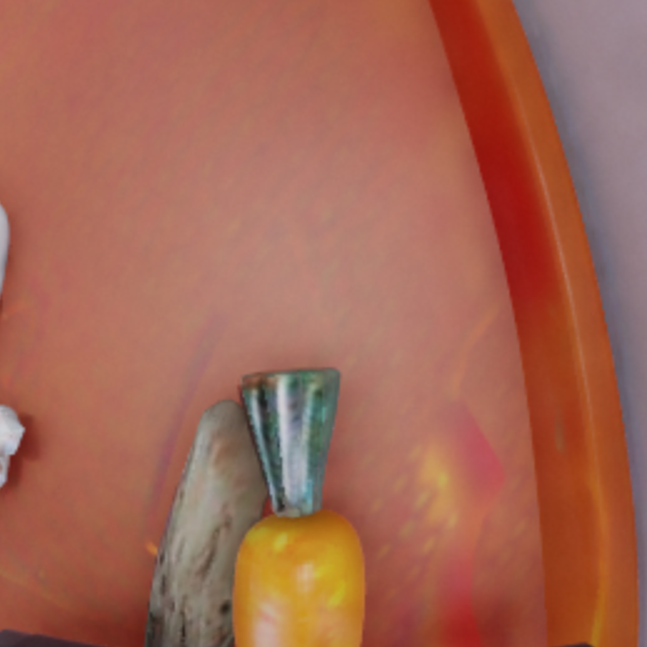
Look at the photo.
Operator: Guess how far point x=383, y=308 is from the lens. Use mm. Answer in JSON.
Robot: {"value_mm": 128}
Operator: Please tell me whether the carrot near x=301, y=543 or point x=123, y=318 is farther from the camera. Answer in JSON.
Robot: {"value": "point x=123, y=318"}
Operator: More than 300mm between the camera and point x=61, y=308? Answer in JSON.
Robot: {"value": false}
Operator: Tell me how far into the scene point x=306, y=76 sits, measured from the camera. Use mm. Answer in JSON.
Robot: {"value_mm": 134}
Operator: i need the depth for point x=453, y=443
Use mm. Answer in JSON.
Robot: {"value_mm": 125}
